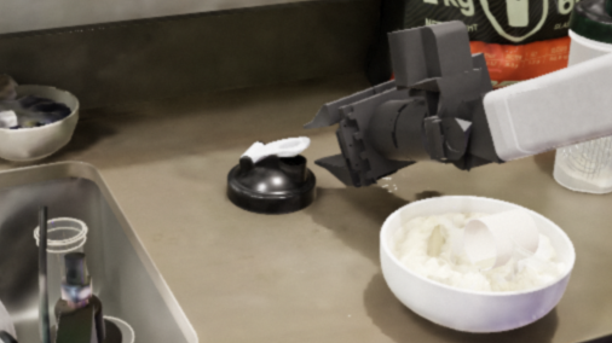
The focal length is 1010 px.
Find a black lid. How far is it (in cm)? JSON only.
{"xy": [273, 178], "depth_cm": 104.8}
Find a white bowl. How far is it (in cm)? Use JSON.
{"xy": [448, 306], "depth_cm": 82.0}
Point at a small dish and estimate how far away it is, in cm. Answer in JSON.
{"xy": [32, 137], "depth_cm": 109.9}
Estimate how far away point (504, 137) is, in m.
0.780
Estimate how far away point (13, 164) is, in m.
1.130
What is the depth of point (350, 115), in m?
0.961
